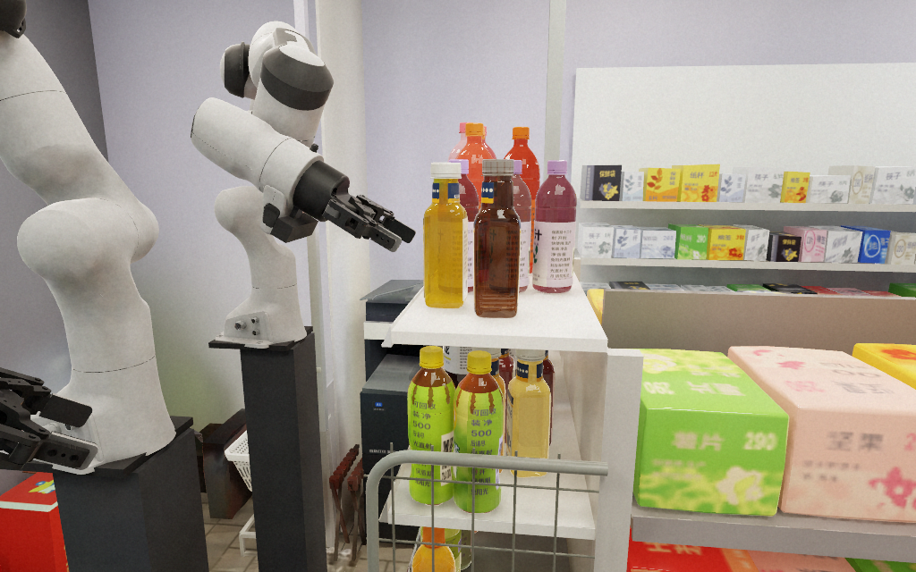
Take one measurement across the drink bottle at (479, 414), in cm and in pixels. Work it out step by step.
True size ≈ 6.4 cm
Endpoints: (453, 414), (503, 414)
Apparent size = 503 - 453 = 50 px
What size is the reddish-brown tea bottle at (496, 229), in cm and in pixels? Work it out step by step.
True size ≈ 18.1 cm
Endpoints: (496, 176), (496, 318)
Apparent size = 318 - 176 = 142 px
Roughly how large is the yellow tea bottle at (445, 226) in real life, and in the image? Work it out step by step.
True size ≈ 17.8 cm
Endpoints: (445, 178), (445, 308)
Apparent size = 308 - 178 = 130 px
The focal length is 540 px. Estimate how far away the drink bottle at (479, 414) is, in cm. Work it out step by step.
Depth = focal length · true size / apparent size = 540 · 6.4 / 50 = 69.1 cm
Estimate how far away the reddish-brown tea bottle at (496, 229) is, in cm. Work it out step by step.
Depth = focal length · true size / apparent size = 540 · 18.1 / 142 = 68.8 cm
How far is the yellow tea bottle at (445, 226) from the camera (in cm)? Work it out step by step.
Depth = focal length · true size / apparent size = 540 · 17.8 / 130 = 73.9 cm
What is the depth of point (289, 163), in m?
0.72
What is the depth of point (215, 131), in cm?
72.5
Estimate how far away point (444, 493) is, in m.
0.72
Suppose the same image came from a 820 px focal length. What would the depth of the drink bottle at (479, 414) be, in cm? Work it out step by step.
Depth = focal length · true size / apparent size = 820 · 6.4 / 50 = 105.0 cm
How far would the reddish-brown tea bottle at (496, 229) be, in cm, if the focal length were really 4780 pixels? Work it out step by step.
Depth = focal length · true size / apparent size = 4780 · 18.1 / 142 = 609.3 cm
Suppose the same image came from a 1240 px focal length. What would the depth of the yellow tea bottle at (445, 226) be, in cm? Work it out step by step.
Depth = focal length · true size / apparent size = 1240 · 17.8 / 130 = 169.8 cm
